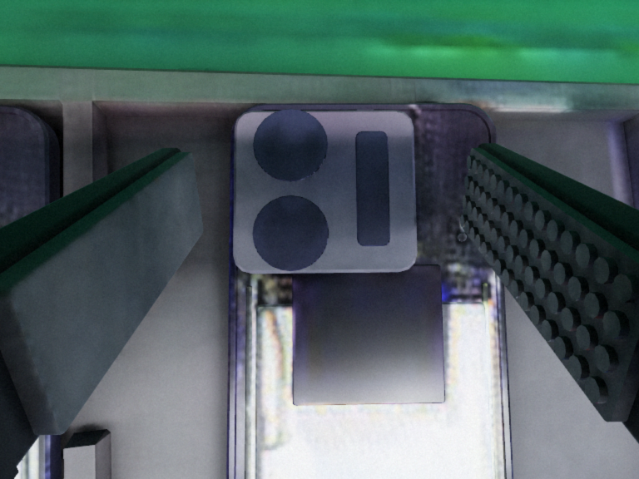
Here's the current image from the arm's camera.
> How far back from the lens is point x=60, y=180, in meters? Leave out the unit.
0.125
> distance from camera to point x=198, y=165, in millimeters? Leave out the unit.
131
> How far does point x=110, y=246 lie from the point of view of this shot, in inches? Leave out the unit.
2.5
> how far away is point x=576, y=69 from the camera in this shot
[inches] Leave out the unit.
7.0
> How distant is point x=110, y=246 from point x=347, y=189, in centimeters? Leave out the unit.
6.8
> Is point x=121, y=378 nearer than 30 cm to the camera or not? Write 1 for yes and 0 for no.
1
